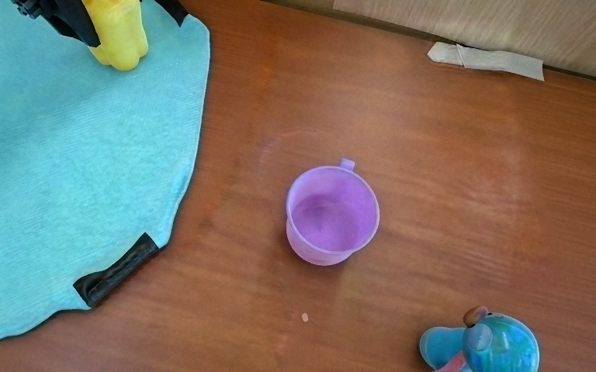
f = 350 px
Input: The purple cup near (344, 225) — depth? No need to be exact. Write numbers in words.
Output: Twenty-four centimetres
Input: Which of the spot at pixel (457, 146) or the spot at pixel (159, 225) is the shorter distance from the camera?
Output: The spot at pixel (159, 225)
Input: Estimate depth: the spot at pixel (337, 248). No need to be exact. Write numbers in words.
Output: Twenty-three centimetres
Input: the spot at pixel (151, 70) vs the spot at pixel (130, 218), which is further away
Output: The spot at pixel (151, 70)
